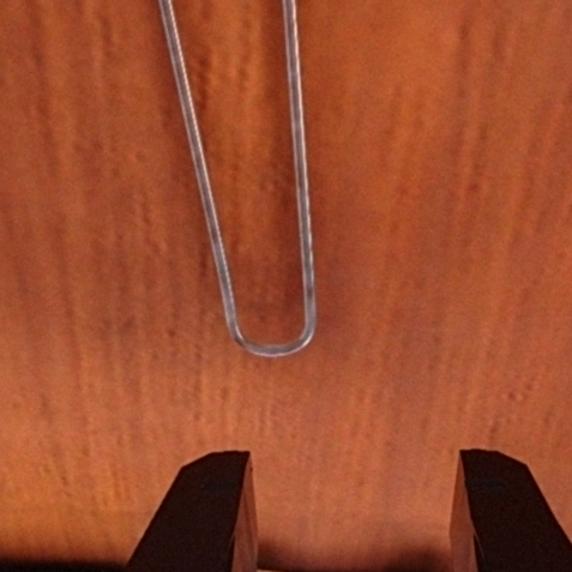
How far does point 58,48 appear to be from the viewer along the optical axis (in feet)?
0.40

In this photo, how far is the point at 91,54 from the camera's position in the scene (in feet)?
0.40

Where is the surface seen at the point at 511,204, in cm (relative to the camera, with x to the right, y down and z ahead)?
(4.0, -1.5, 13.5)

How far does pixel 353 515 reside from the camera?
0.20m

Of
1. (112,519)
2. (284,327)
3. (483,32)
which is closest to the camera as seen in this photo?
(483,32)

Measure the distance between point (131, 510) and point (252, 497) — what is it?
7.7 cm

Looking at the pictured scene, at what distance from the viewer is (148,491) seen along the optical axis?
0.20 m

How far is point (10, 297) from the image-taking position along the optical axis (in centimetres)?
15.6

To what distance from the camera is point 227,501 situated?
0.403 feet

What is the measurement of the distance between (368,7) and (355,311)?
0.200ft

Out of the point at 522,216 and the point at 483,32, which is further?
the point at 522,216

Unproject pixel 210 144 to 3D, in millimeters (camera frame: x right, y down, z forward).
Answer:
(-13, -24, 131)

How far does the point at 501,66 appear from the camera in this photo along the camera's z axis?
0.12m

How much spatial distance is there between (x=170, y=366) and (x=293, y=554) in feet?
0.26

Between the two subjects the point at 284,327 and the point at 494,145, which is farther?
the point at 284,327

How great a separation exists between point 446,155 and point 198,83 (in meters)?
0.04

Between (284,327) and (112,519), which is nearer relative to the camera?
(284,327)

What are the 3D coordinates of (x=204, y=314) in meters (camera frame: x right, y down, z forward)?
(-0.016, 0.006, 0.157)

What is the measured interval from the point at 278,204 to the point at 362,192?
15mm

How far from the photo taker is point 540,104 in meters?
0.12

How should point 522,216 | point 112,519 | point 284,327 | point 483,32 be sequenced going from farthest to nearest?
1. point 112,519
2. point 284,327
3. point 522,216
4. point 483,32

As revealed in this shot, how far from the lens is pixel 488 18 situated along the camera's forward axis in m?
0.11

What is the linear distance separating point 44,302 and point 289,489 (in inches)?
3.10
